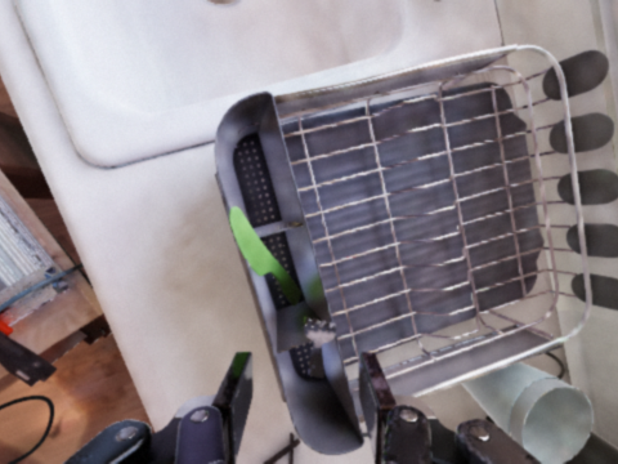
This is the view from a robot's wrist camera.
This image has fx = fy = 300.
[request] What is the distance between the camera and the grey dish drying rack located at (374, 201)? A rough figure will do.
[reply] 38 cm
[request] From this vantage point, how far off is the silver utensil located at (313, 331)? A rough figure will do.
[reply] 24 cm
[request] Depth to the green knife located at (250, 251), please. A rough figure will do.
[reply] 22 cm
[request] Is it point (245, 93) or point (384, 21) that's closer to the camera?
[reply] point (245, 93)
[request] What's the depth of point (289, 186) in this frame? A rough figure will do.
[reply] 25 cm
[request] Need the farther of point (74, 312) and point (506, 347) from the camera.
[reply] point (74, 312)
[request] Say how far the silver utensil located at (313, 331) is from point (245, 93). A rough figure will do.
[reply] 28 cm
